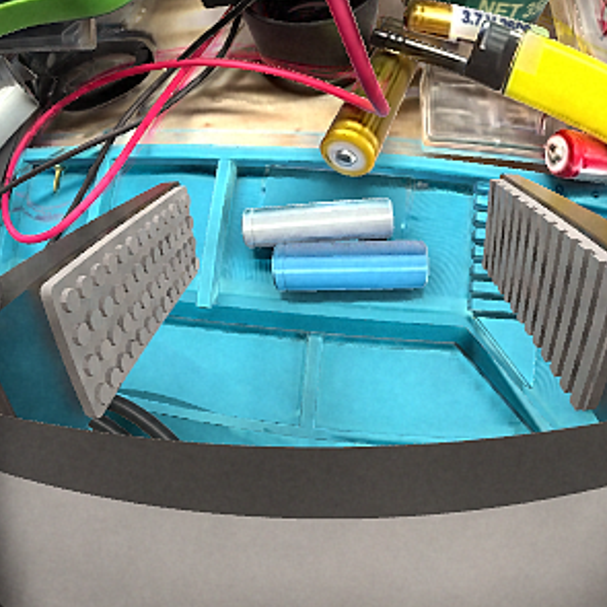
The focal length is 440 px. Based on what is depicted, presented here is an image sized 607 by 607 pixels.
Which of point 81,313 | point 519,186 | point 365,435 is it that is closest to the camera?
point 81,313

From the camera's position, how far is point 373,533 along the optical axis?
1.9cm

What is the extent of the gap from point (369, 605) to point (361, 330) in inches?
4.93

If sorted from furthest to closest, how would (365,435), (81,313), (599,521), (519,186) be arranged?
(365,435) > (519,186) > (81,313) > (599,521)

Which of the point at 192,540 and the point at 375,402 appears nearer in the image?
the point at 192,540

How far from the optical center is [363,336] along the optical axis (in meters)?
0.141

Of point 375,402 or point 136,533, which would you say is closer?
point 136,533

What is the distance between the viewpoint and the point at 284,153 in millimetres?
144

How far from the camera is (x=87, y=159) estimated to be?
0.156m

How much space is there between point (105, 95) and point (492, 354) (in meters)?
0.187

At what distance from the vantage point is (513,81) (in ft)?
0.379

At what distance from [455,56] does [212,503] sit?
152 millimetres

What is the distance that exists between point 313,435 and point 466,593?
0.435 feet

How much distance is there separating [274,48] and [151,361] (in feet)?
0.396

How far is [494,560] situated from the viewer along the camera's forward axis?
1.6 centimetres

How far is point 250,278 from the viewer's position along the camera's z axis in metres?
0.151

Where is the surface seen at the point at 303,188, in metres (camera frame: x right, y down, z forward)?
(0.000, -0.041, 0.151)

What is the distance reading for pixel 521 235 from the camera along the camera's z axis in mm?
72

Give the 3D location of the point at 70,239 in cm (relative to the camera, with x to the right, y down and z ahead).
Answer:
(-3.7, -0.9, 6.3)

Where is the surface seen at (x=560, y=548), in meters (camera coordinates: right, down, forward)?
(0.012, 0.012, 0.016)

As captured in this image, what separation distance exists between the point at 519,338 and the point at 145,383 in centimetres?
13.4

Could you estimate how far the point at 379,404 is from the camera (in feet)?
0.470

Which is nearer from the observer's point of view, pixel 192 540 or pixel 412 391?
pixel 192 540
